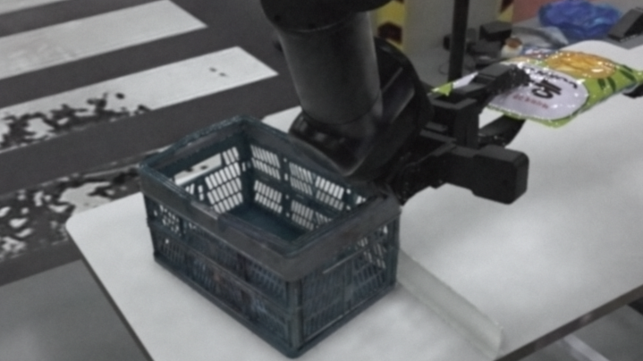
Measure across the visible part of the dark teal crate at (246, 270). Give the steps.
Physical size ≈ 35.1 cm
Edges: (164, 149), (375, 302)
Size in pixels = √((375 - 164)² + (302 - 149)²) = 261 px
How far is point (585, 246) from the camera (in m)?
1.090
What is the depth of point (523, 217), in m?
1.158
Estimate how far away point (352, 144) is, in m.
0.728
